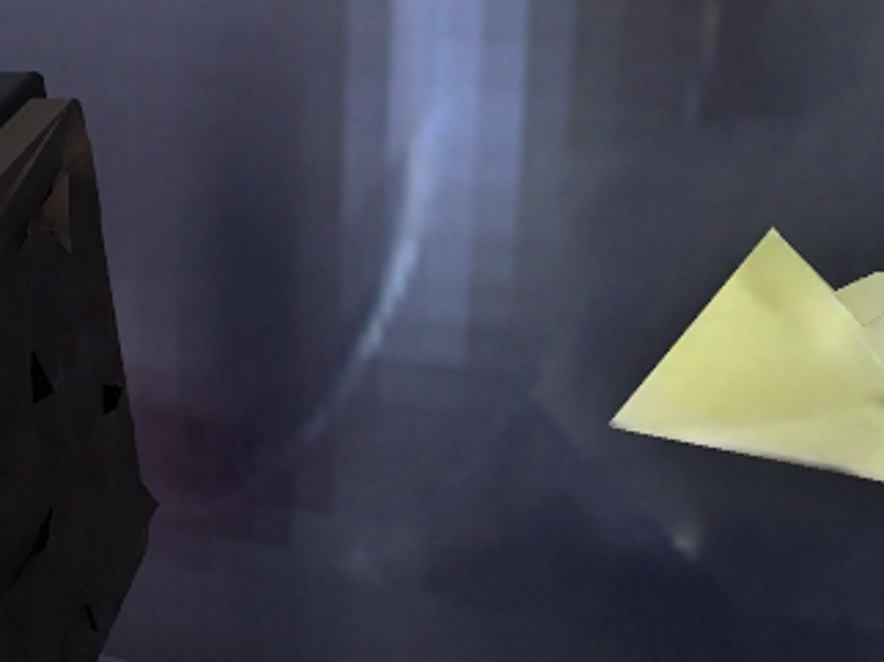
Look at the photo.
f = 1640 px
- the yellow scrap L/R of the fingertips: right
